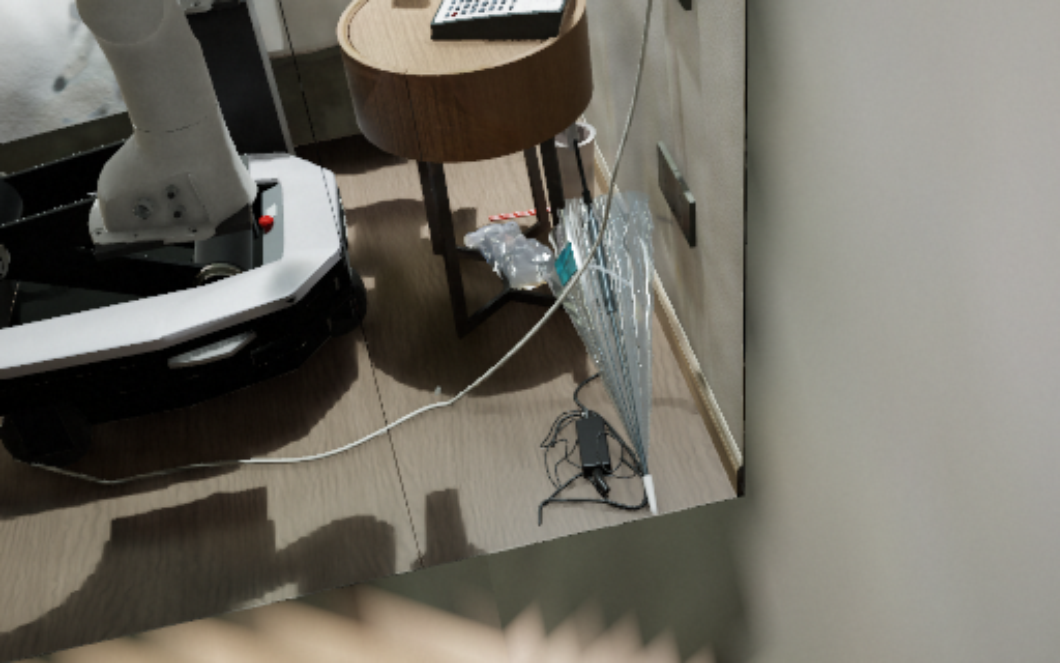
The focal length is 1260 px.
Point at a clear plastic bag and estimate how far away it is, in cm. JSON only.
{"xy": [491, 243], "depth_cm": 238.1}
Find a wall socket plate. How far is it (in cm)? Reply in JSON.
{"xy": [688, 222], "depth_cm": 184.2}
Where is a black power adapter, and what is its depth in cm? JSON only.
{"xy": [582, 431], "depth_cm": 199.3}
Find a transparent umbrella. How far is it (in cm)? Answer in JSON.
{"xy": [601, 307], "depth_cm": 200.2}
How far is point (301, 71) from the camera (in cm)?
251.9
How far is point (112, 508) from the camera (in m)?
2.014
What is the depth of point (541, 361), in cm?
217.1
